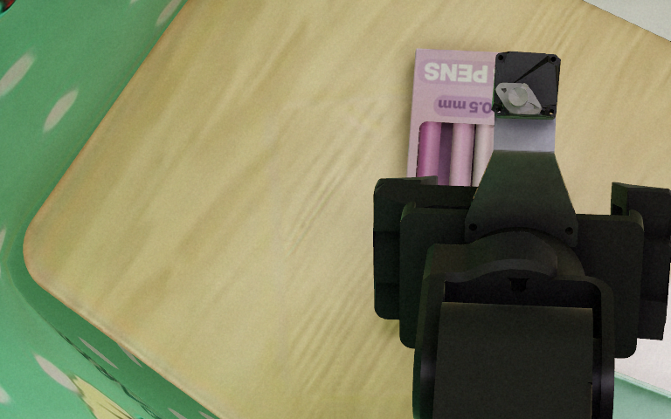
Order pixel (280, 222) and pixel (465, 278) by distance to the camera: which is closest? Pixel (465, 278).
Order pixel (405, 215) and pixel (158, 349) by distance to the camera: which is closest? Pixel (405, 215).
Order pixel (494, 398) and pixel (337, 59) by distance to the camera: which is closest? Pixel (494, 398).
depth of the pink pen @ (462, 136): Approx. 35.1 in.
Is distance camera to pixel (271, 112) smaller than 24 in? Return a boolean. False
